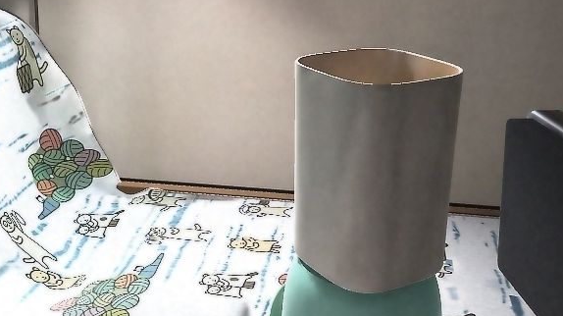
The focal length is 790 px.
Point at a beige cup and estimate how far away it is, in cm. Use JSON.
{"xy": [369, 154], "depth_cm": 35.5}
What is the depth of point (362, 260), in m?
0.37
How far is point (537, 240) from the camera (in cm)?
8.9
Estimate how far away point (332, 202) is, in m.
0.37
